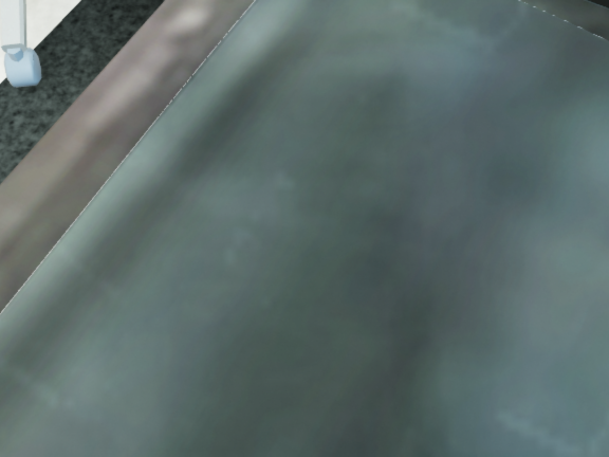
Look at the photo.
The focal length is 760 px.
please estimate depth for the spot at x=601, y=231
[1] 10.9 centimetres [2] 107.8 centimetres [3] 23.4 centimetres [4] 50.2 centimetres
[3]
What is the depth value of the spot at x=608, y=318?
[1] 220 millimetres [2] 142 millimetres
[1]
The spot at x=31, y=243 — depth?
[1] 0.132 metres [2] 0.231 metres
[2]
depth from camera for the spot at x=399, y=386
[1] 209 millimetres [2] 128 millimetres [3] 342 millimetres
[1]
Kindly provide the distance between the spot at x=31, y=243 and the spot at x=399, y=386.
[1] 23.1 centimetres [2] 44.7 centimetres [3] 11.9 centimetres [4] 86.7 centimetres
[3]
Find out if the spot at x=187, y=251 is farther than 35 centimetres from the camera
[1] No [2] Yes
[1]
